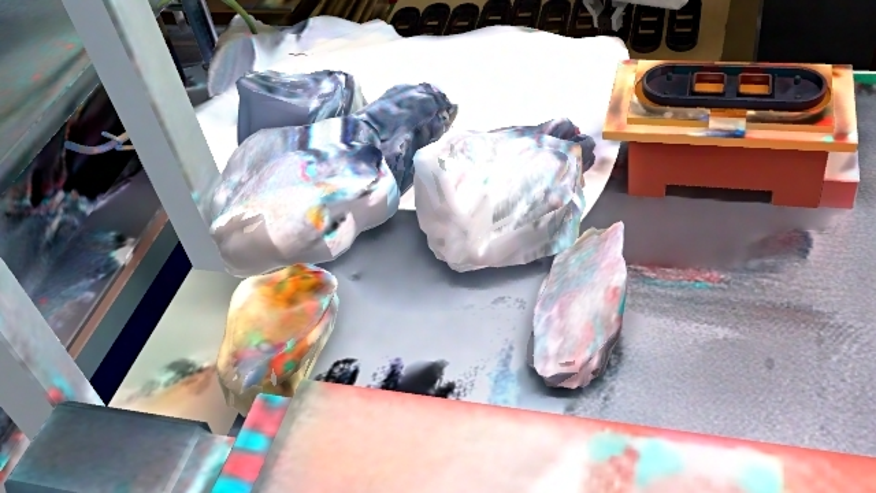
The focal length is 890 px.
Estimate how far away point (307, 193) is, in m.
0.691
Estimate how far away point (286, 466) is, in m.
0.465
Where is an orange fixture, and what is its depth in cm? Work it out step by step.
Location: (671, 136)
Edges: (602, 129), (858, 137)
Size in pixels = √((858 − 602)² + (137 − 129)²) = 256 px
True size ≈ 18.7 cm
Distance from the camera = focal length × true size / size in pixels = 890 × 18.7 / 256 = 65.0 cm
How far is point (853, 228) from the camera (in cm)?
69.3
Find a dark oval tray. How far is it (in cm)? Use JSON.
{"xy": [637, 37], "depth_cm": 138.2}
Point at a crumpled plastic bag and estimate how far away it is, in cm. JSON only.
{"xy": [285, 195], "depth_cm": 68.9}
